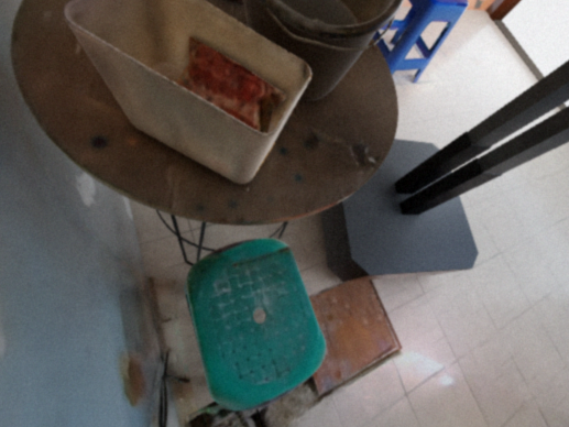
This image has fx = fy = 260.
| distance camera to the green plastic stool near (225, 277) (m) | 0.571 |
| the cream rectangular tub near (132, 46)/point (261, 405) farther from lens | point (261, 405) |
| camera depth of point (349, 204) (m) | 0.988 |
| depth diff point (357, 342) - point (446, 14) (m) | -0.275 |
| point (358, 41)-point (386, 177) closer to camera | point (358, 41) |
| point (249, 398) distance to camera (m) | 0.510 |
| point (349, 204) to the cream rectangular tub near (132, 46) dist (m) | 0.826 |
